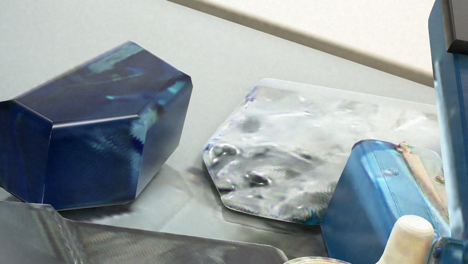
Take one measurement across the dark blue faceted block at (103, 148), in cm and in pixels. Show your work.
Physical size ≈ 9.4 cm
Opposite edges: (66, 70), (128, 201)
Size in the image = sqrt((128 - 66)^2 + (201 - 70)^2) = 145 px
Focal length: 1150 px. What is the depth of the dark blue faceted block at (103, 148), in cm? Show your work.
Distance from the camera = focal length * physical size / size in the image = 1150 * 9.4 / 145 = 74.6 cm
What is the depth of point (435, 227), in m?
0.651
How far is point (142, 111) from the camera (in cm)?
73.1
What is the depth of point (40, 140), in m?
0.677
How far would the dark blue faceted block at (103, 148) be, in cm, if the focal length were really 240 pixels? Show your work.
Distance from the camera = focal length * physical size / size in the image = 240 * 9.4 / 145 = 15.6 cm
